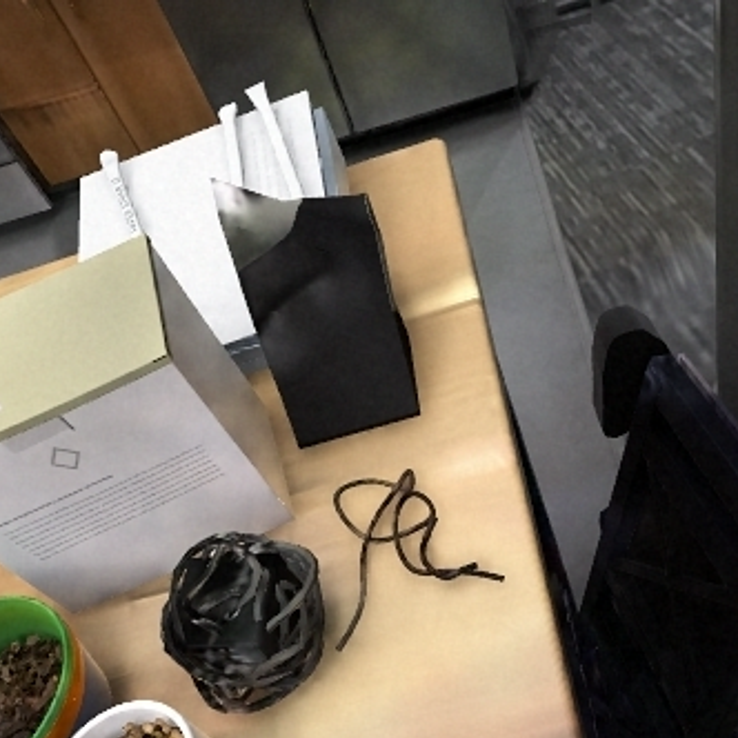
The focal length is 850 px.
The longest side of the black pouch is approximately 15.9 centimetres.
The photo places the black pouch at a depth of 55.6 centimetres.
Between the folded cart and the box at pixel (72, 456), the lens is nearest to the box.
